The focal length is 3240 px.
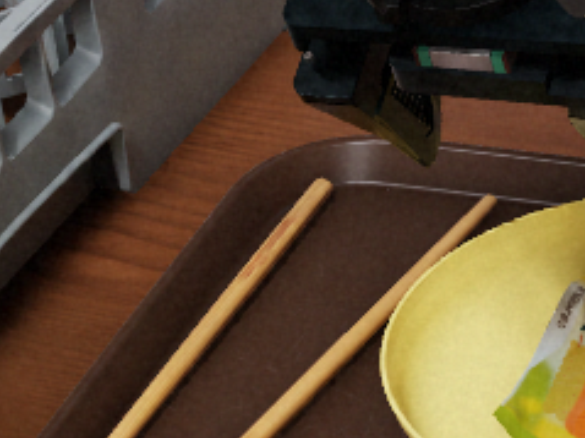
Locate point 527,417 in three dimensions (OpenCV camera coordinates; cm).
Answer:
(7.7, 6.5, 105.6)

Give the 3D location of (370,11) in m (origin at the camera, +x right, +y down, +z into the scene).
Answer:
(0.023, -0.061, 0.952)

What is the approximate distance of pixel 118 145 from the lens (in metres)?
1.23

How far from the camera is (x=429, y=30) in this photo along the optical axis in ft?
3.09

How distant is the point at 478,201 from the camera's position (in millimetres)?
1203

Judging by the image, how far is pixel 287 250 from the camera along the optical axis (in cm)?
119.0

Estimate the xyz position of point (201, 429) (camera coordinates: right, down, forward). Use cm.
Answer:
(-3.1, 7.2, 110.1)

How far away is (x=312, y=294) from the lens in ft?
3.82

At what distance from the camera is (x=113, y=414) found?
3.636ft

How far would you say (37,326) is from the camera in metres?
1.17

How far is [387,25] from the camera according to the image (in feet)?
3.11

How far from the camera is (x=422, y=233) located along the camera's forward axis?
1.19 metres
